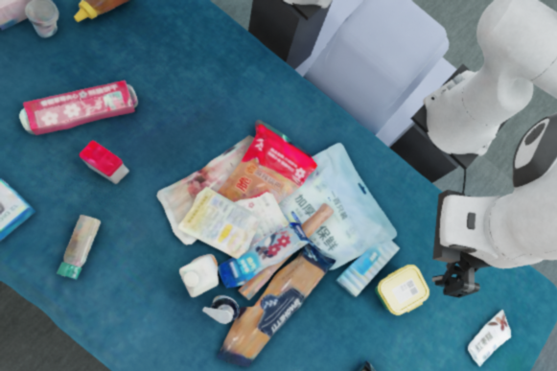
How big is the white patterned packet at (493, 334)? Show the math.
Actual size ≈ 10.6 cm
Edge pixels: (471, 355), (507, 322)
Size in the image = √((507 - 471)² + (355 - 322)²) = 49 px
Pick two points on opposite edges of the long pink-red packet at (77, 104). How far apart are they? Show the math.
Actual size ≈ 6.5 cm
Edge pixels: (74, 91), (82, 124)
Size in the image = √((82 - 74)² + (124 - 91)²) = 34 px
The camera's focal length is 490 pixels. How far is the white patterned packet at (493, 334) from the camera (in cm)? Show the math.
Distance from the camera = focal length · actual size / size in the image = 490 · 10.6 / 49 = 106.0 cm
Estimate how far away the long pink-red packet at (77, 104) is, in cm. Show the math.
Distance from the camera = focal length · actual size / size in the image = 490 · 6.5 / 34 = 93.7 cm
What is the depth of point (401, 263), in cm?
104.3
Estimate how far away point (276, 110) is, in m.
1.07
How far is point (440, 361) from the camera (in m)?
1.01
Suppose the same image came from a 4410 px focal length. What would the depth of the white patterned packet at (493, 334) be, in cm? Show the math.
Distance from the camera = focal length · actual size / size in the image = 4410 · 10.6 / 49 = 954.0 cm
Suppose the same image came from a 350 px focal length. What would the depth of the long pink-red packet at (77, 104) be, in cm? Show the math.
Distance from the camera = focal length · actual size / size in the image = 350 · 6.5 / 34 = 66.9 cm
